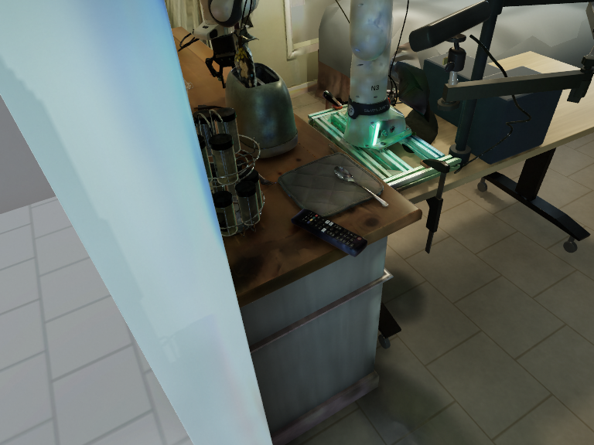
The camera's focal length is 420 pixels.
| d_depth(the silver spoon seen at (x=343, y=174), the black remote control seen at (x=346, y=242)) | 0.20 m |
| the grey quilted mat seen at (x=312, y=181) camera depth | 1.05 m |
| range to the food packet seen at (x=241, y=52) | 1.07 m |
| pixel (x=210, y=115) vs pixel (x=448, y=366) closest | Pixel (x=210, y=115) |
